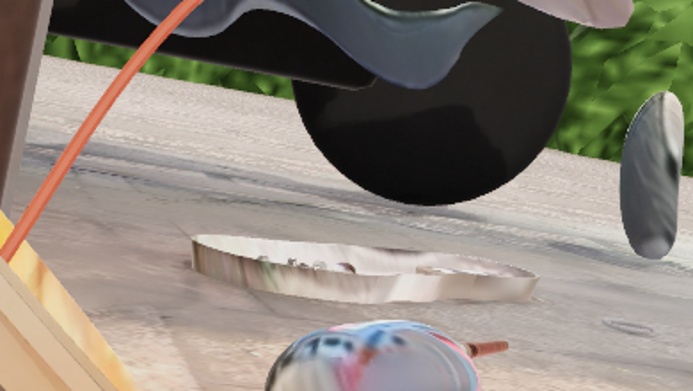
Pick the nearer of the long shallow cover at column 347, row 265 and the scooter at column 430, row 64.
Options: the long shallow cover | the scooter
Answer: the long shallow cover
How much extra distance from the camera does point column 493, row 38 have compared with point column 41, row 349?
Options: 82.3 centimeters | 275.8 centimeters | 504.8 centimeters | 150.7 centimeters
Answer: 150.7 centimeters
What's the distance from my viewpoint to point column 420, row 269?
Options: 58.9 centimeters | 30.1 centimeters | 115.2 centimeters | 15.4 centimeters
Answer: 115.2 centimeters
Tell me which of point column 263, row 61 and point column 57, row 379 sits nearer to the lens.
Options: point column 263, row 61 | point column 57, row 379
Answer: point column 57, row 379
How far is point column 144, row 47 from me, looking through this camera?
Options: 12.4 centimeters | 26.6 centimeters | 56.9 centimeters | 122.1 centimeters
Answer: 56.9 centimeters
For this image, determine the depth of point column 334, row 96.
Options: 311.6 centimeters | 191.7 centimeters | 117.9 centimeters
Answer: 191.7 centimeters
